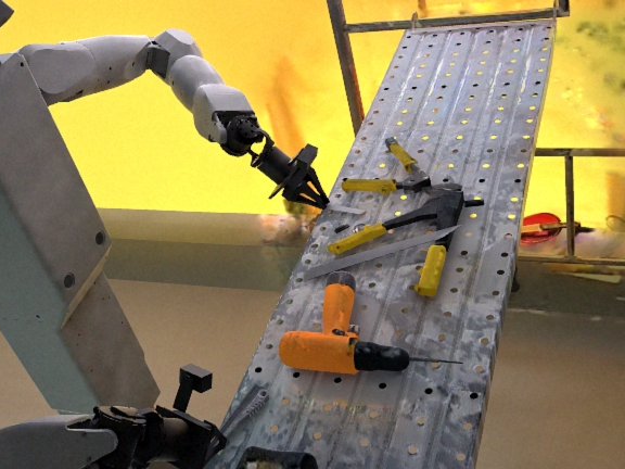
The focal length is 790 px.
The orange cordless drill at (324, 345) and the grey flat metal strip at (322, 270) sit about 0.24 m from each other.
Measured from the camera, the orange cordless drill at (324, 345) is 1.21 m away.
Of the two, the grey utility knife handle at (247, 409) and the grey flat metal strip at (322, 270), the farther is the grey flat metal strip.
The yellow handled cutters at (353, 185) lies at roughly 1.57 m from the camera.
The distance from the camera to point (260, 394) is 1.23 m.
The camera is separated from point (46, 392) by 1.66 m.
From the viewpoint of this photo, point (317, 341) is 1.22 m away.
